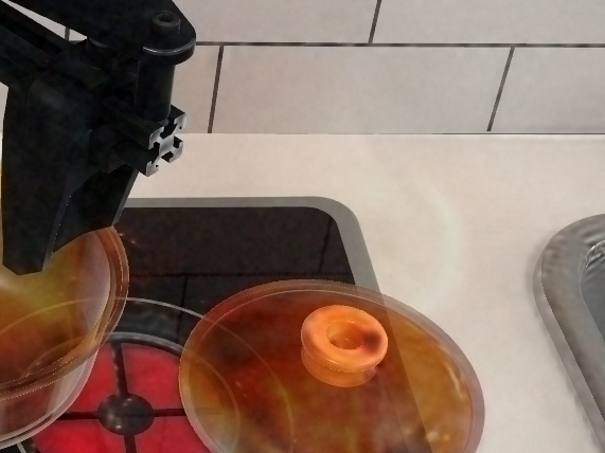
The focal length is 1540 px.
**Question:** So how far away from us is the clear orange lid located at (324, 418) in this picture?
[a] 72.3 centimeters
[b] 40.4 centimeters
[c] 129.7 centimeters
**Answer:** [b] 40.4 centimeters

**Question:** Give the depth of point (211, 50) relative to the camera.
[a] 22.9 centimeters
[b] 5.0 centimeters
[c] 10.7 centimeters
[d] 49.2 centimeters
**Answer:** [d] 49.2 centimeters

**Question:** Which is further into the scene, point (37, 447) or point (501, 13)?
[a] point (37, 447)
[b] point (501, 13)
**Answer:** [b] point (501, 13)

**Question:** How far from the camera would you say point (2, 24) is?
[a] 29.9 centimeters
[b] 57.8 centimeters
**Answer:** [a] 29.9 centimeters

**Question:** Depth reading at point (53, 239)?
[a] 29.9 centimeters
[b] 91.4 centimeters
[c] 159.8 centimeters
[d] 52.3 centimeters
**Answer:** [a] 29.9 centimeters

**Question:** What's the 3D distance the clear orange lid located at (324, 418) to point (501, 277)?
[a] 10.2 centimeters
[b] 18.3 centimeters
**Answer:** [a] 10.2 centimeters

